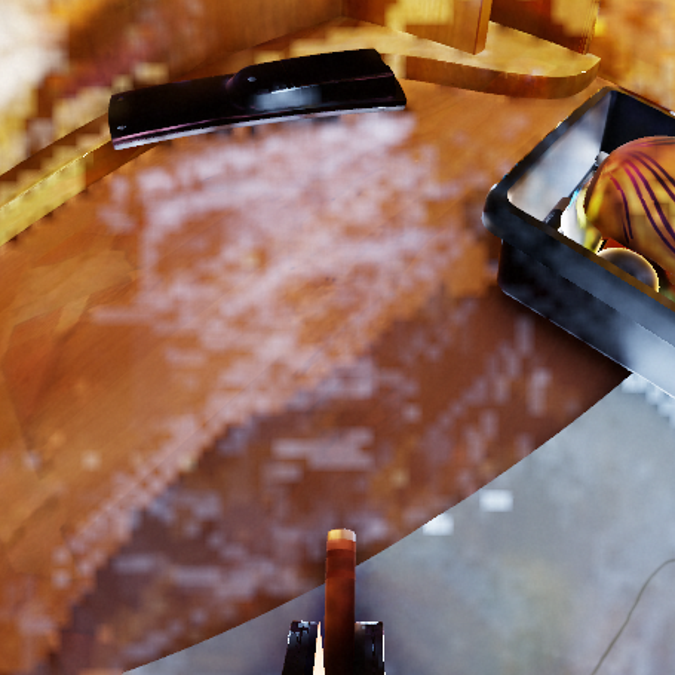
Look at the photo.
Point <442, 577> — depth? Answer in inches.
From the lens, point <442, 577> is about 6 inches away.
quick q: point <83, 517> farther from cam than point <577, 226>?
no
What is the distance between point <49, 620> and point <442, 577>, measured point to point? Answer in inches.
The Euclidean distance from point <49, 620> to point <442, 577> measures 5 inches.
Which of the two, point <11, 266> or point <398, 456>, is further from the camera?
Given point <11, 266> and point <398, 456>, the farther one from the lens is point <11, 266>.
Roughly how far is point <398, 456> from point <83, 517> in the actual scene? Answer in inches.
The Euclidean distance from point <398, 456> to point <83, 517> measures 5 inches.
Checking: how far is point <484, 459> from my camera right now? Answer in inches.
Point <484, 459> appears at a camera distance of 6 inches.
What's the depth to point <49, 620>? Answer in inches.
As far as I can tell, point <49, 620> is 5 inches from the camera.
